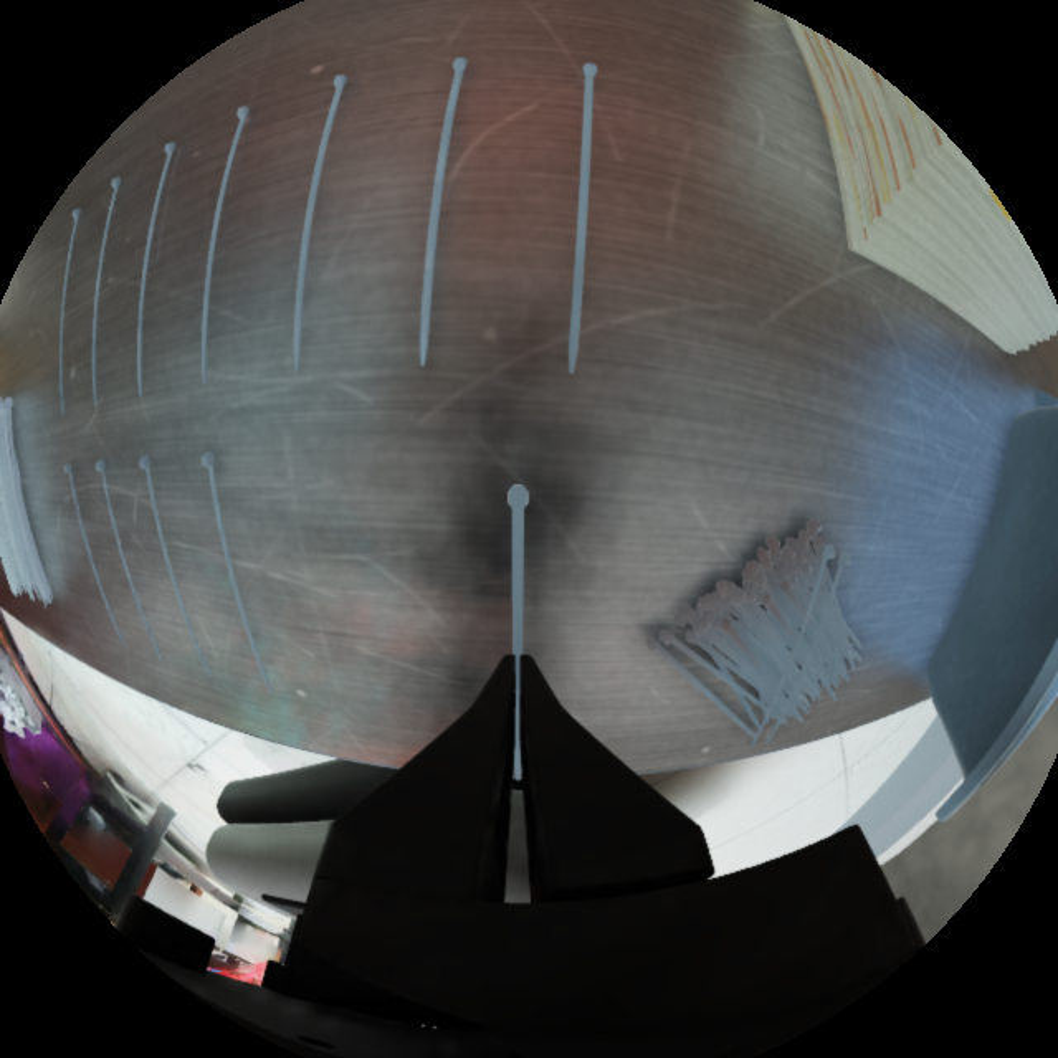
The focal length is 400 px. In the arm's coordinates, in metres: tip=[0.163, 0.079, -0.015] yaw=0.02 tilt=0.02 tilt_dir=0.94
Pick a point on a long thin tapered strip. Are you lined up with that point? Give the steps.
Long thin tapered strip: at (425, 301)
Going straight down, the gripper lands at: (517, 616)
Offset right in the picture ≈ -0.027 m
Offset up in the picture ≈ 0.102 m
Picture right, in the arm's axes = (cos(yaw), sin(yaw)) = (cos(0.02), sin(0.02)) = (1.000, 0.020)
Picture up, in the arm's axes = (-sin(yaw), cos(yaw)) = (-0.020, 1.000)
Move = offset right × picture right + offset up × picture up = -0.027 × (1.000, 0.020) + 0.102 × (-0.020, 1.000) = (-0.029, 0.101) m
New position = tip + move = (0.163, 0.079) + (-0.029, 0.101) = (0.134, 0.180) m
Distance to move = √((-0.029)² + 0.101²) = 0.105 m
Lined up (within 0.02 m)? 0.105 ≥ 0.02, so no
